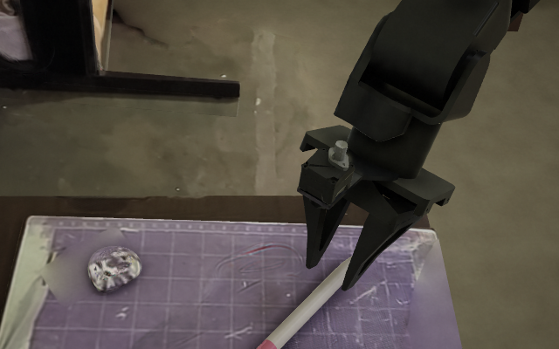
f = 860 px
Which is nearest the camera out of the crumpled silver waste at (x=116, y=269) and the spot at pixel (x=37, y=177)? The crumpled silver waste at (x=116, y=269)
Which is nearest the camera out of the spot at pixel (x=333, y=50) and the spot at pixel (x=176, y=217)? The spot at pixel (x=176, y=217)
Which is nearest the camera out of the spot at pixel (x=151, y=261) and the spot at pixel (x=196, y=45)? The spot at pixel (x=151, y=261)
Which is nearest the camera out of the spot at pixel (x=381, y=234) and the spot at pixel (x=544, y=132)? The spot at pixel (x=381, y=234)
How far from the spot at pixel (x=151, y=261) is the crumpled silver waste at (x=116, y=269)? 0.03 meters
